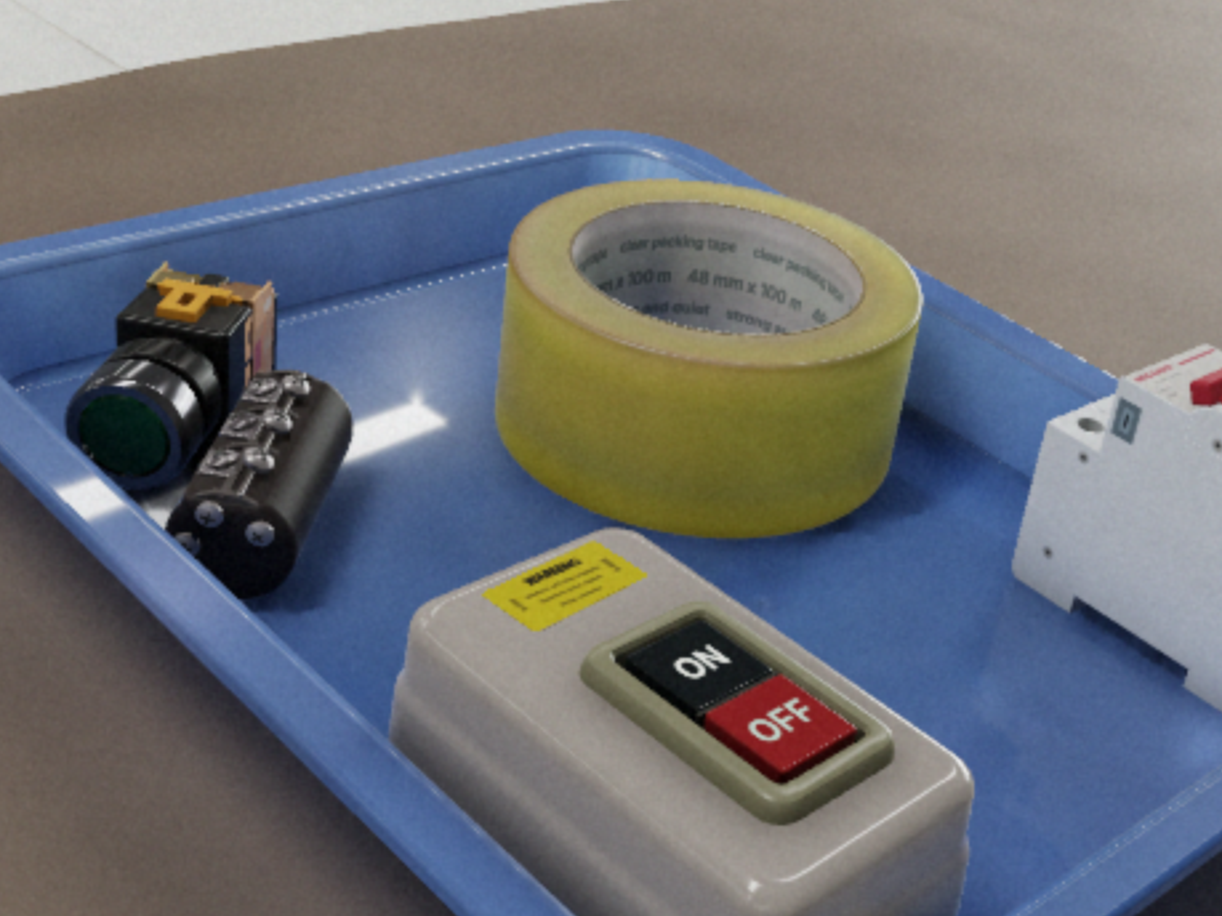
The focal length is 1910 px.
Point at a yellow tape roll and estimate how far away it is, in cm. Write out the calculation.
Position in the image: (616, 288)
Edges: (500, 325), (904, 393)
Size in the image = sqrt((904 - 500)**2 + (393 - 325)**2) = 410 px
Actual size ~ 10.6 cm
Depth = focal length * actual size / size in the image = 1910 * 10.6 / 410 = 49.4 cm
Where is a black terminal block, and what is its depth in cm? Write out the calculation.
Position in the image: (230, 517)
Edges: (210, 448), (319, 512)
Size in the image = sqrt((319 - 210)**2 + (512 - 448)**2) = 126 px
Actual size ~ 2.9 cm
Depth = focal length * actual size / size in the image = 1910 * 2.9 / 126 = 44.0 cm
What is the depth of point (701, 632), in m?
0.36
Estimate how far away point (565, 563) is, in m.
0.38
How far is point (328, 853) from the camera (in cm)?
37.6
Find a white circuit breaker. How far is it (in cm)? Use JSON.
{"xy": [1186, 469], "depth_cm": 44.7}
